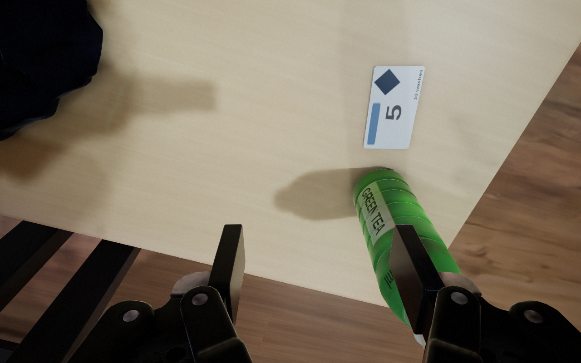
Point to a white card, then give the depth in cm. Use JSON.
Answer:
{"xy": [398, 107], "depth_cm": 36.2}

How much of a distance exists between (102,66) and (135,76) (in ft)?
0.102

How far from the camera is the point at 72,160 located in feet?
1.293

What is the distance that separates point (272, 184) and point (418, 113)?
173 mm

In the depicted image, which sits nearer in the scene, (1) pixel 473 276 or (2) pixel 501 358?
(2) pixel 501 358

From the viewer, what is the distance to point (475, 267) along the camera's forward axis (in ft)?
3.383

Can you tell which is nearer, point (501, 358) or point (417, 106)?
point (501, 358)

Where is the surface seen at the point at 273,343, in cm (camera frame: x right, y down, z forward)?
(-5.6, 53.7, 118.5)

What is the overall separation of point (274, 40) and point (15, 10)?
22.0 centimetres

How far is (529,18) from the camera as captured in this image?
1.069 ft

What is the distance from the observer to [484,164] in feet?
1.290

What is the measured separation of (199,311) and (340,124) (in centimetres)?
30.0

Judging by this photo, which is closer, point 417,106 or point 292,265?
point 417,106

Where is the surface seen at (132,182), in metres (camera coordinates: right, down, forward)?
(-0.179, 0.001, 0.406)

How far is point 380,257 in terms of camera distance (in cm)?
28.8

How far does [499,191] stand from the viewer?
0.915 m

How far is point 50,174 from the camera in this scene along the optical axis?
0.402 m

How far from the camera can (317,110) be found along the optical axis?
0.366 m
